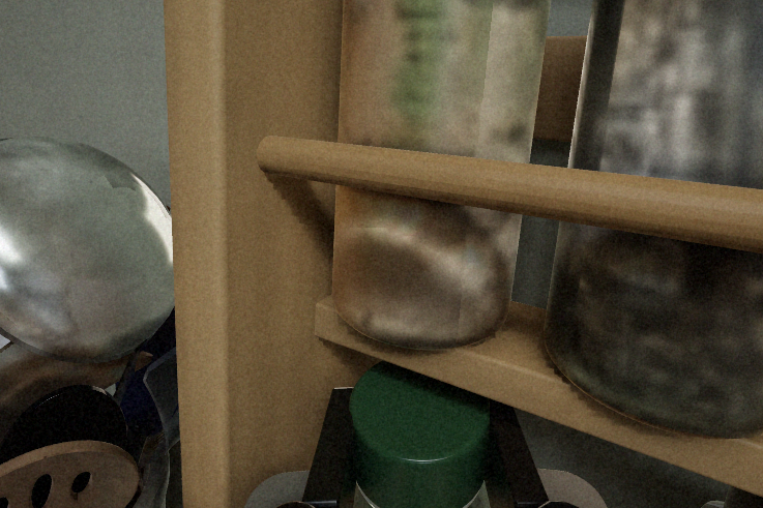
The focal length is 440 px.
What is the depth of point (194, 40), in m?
0.076
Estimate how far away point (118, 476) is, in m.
0.157
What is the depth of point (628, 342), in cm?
7.3
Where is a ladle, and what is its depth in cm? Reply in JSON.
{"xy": [5, 204], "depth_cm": 14.1}
